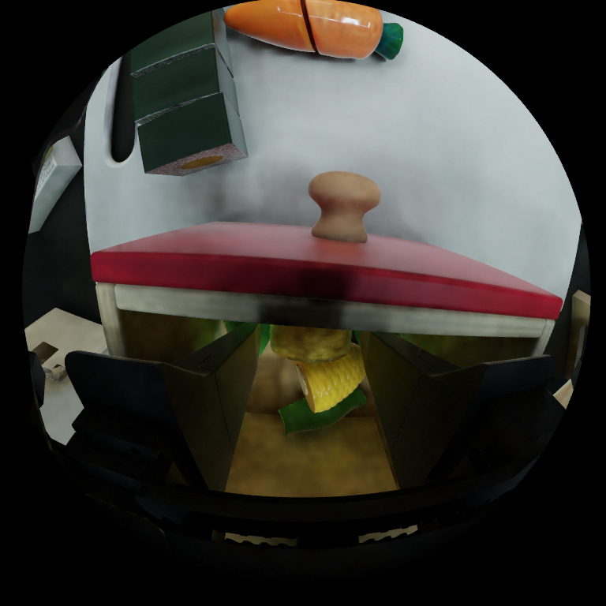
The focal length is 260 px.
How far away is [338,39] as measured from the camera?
0.067 meters

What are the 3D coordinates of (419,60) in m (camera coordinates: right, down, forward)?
(0.062, -0.130, 0.086)

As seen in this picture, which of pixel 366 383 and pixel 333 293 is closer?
pixel 333 293

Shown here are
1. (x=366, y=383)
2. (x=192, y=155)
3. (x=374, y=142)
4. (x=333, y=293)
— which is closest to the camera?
(x=333, y=293)

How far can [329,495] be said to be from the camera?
0.357 ft

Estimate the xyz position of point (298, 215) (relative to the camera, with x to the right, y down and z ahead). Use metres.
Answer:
(-0.002, -0.042, 0.121)

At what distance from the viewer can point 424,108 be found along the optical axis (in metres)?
0.098

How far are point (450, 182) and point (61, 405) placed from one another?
0.233 metres

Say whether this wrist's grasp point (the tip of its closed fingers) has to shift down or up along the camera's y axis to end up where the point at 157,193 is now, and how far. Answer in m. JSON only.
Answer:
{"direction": "up", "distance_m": 0.070}

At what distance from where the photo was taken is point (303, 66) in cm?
9.0

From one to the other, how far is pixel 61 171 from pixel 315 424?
218 millimetres

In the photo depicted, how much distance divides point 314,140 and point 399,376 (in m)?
0.108

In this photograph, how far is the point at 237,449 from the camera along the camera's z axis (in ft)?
0.436

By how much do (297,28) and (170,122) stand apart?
0.213 feet

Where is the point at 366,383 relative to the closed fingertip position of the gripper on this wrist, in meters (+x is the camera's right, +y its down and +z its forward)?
(0.037, 0.038, 0.041)

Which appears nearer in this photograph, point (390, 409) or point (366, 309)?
point (366, 309)

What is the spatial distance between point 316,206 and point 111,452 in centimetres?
12.2

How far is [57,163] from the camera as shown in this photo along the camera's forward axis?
85mm

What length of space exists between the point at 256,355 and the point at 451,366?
0.072 metres

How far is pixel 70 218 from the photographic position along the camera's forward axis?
0.120 meters

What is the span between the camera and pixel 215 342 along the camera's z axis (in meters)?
0.082

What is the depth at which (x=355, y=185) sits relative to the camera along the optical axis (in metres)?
0.066

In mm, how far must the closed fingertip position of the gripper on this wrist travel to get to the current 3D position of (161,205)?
100

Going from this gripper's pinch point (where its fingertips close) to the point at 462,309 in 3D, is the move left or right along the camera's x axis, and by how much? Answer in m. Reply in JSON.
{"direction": "right", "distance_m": 0.028}

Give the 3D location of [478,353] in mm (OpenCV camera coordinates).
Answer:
(61, 18, 75)

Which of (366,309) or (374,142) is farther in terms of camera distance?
(374,142)

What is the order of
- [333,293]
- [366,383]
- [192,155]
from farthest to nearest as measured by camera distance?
[366,383] → [192,155] → [333,293]
